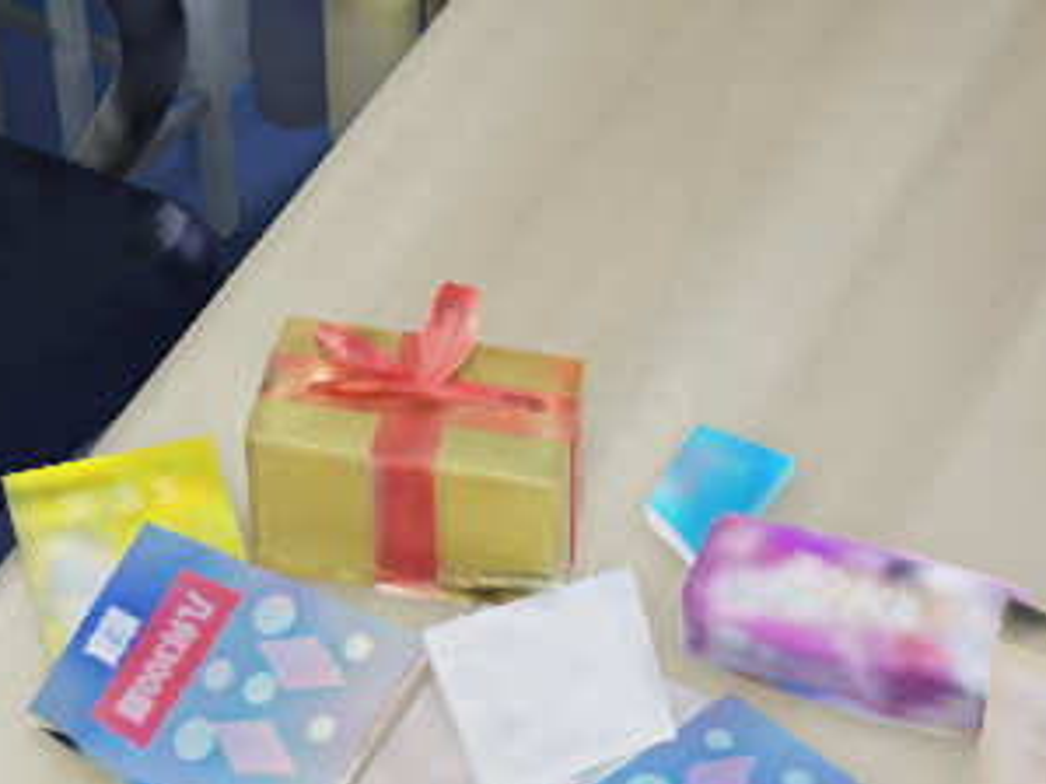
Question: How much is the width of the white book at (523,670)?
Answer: I'd put it at 0.13 m.

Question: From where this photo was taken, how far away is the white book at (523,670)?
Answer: Maybe 2.21 m.

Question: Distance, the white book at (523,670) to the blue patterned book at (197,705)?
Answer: They're about 0.20 m apart.

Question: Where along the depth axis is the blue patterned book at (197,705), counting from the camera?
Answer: I'd say 2.21 m.

